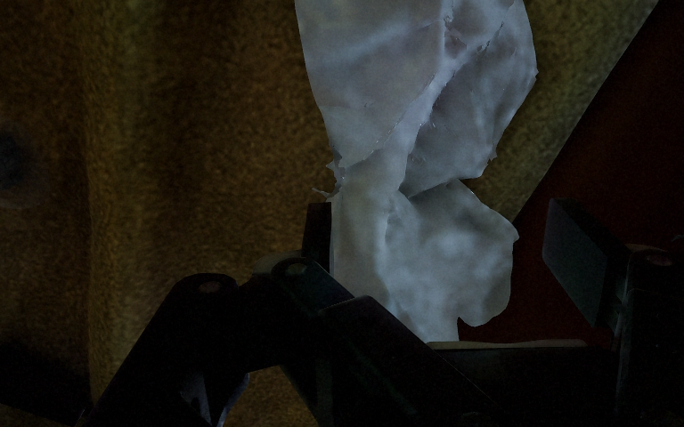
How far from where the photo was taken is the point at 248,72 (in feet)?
0.655

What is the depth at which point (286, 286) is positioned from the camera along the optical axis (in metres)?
0.110

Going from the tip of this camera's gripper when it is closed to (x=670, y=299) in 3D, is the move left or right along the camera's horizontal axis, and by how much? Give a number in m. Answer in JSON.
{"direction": "right", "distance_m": 0.030}

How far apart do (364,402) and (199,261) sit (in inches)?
6.78

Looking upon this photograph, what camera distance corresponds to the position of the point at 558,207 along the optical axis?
15.2cm

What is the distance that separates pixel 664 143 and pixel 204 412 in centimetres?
21.9

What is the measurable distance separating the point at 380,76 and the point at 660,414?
4.65 inches

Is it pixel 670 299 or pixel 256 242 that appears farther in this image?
pixel 256 242

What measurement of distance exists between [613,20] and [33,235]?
0.256 metres

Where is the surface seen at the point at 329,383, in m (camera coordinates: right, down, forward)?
(-0.002, 0.032, 0.099)

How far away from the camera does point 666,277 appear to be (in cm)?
11.0

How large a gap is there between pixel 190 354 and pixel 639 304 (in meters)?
0.081

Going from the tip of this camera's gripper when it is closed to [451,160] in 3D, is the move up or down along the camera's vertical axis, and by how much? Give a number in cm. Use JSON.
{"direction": "up", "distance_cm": 2.2}

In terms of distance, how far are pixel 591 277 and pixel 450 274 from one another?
83mm

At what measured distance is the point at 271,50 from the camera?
0.195 meters

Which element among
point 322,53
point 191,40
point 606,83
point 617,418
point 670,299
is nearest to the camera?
point 617,418

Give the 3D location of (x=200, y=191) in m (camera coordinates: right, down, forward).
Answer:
(-0.059, -0.009, 0.221)

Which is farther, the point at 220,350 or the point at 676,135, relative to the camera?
the point at 676,135

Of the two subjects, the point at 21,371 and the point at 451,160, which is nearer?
the point at 451,160

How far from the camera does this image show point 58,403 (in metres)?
0.261

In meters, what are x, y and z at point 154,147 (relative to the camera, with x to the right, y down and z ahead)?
(-0.071, -0.025, 0.200)

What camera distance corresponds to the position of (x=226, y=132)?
0.691 feet

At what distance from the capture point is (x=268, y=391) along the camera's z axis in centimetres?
28.5

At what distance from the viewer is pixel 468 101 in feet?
0.612

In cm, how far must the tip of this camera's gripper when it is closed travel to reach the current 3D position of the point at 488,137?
5.1

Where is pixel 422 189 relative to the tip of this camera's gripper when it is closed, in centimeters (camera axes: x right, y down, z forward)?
(0.1, -1.2, 3.1)

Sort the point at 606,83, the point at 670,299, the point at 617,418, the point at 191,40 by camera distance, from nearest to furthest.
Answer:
the point at 617,418 < the point at 670,299 < the point at 191,40 < the point at 606,83
